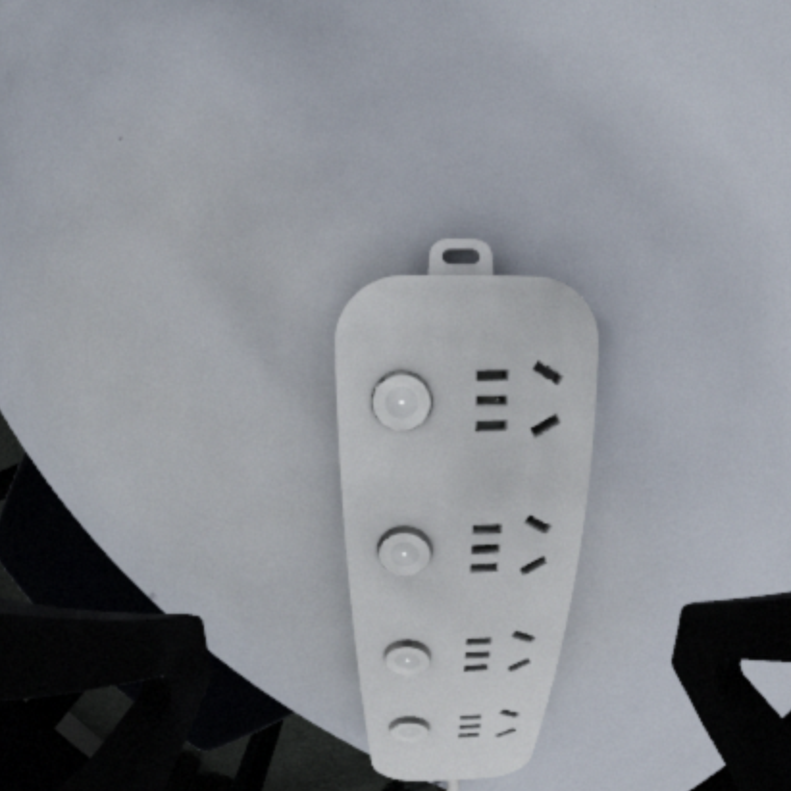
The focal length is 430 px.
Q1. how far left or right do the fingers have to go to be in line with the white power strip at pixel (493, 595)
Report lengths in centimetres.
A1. 1.7 right

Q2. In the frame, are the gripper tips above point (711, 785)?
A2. yes

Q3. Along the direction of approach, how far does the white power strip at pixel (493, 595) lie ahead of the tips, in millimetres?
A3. 52

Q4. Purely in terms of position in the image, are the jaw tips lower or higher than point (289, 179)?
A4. lower

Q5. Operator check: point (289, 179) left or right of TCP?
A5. left

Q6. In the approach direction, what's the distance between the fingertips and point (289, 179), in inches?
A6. 2.1

